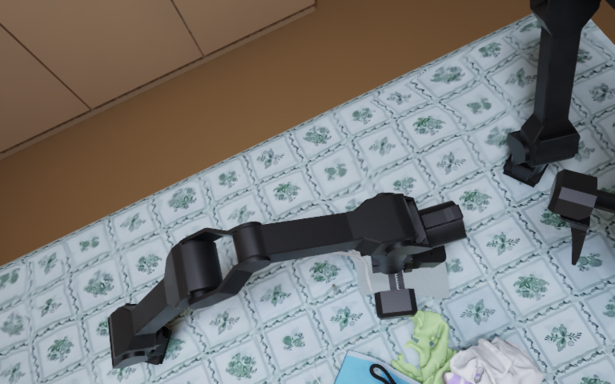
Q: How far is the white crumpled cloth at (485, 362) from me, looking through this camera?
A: The photo places the white crumpled cloth at (485, 362) at a depth of 0.73 metres.
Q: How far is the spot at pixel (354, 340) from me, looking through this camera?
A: The photo places the spot at pixel (354, 340) at a depth of 0.86 metres.
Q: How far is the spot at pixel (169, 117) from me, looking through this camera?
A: The photo places the spot at pixel (169, 117) at a depth of 1.84 metres.
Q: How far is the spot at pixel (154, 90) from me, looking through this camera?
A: The photo places the spot at pixel (154, 90) at a depth of 1.89 metres.
